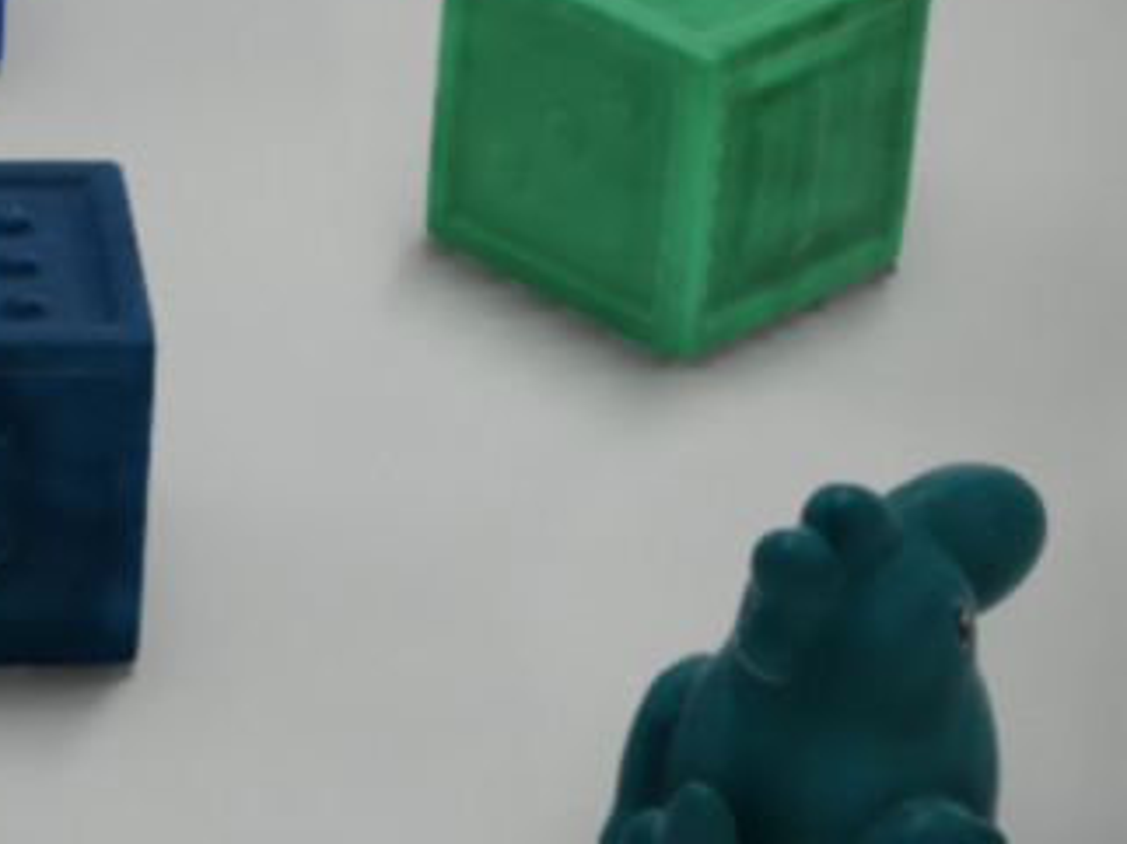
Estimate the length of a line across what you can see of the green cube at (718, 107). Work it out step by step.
True size: about 7.6 cm
Edges: (437, 75), (916, 130)
Size in pixels = sqrt((916 - 437)^2 + (130 - 75)^2) = 482 px
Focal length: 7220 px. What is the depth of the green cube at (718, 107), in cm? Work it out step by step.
Depth = focal length * true size / size in pixels = 7220 * 7.6 / 482 = 113.8 cm
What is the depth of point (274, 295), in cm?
112.3
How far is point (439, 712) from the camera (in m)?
1.02
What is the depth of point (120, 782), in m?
1.00
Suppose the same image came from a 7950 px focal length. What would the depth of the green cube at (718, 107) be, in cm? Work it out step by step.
Depth = focal length * true size / size in pixels = 7950 * 7.6 / 482 = 125.4 cm
